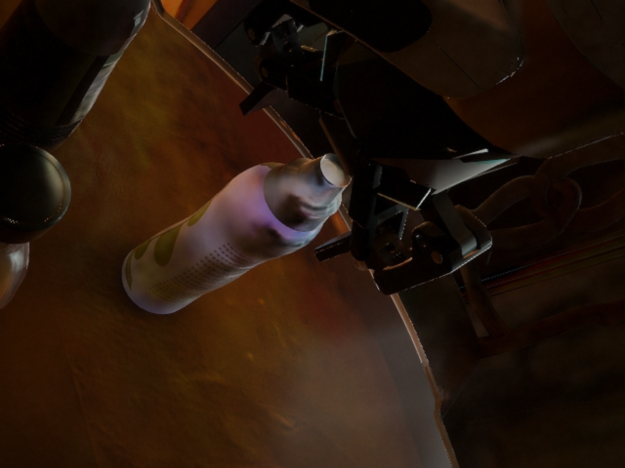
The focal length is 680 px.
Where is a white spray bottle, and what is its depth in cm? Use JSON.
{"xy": [243, 229], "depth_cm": 37.3}
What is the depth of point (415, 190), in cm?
28.0
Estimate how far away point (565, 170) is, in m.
1.045
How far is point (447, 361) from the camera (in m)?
1.115
